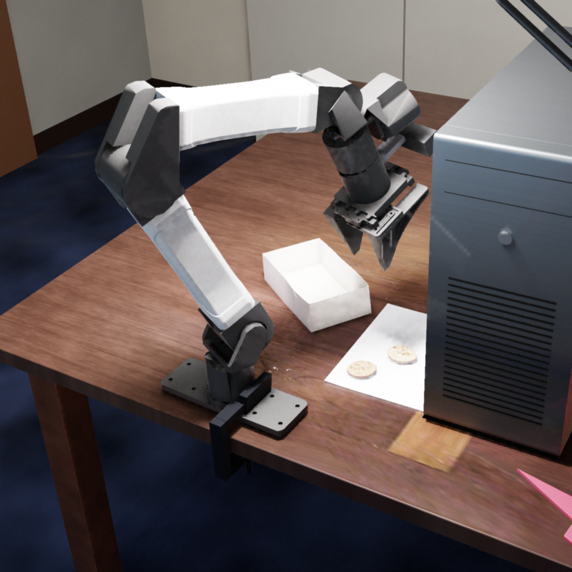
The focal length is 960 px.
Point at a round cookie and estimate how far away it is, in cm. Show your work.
Position in the image: (355, 371)
Edge pixels: (346, 369), (376, 369)
Span in the image = 376 - 346 = 30 px
Actual span ≈ 4.1 cm
Depth = focal length · actual span / span in the image = 960 · 4.1 / 30 = 131.2 cm
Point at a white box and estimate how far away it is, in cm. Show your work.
Position in the image: (287, 272)
Edge pixels: (289, 308), (342, 259)
Span in the image = √((342 - 289)² + (308 - 259)²) = 72 px
Actual span ≈ 11.7 cm
Depth = focal length · actual span / span in the image = 960 · 11.7 / 72 = 156.0 cm
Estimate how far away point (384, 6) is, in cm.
295.3
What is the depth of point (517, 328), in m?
1.08
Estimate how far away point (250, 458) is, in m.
1.22
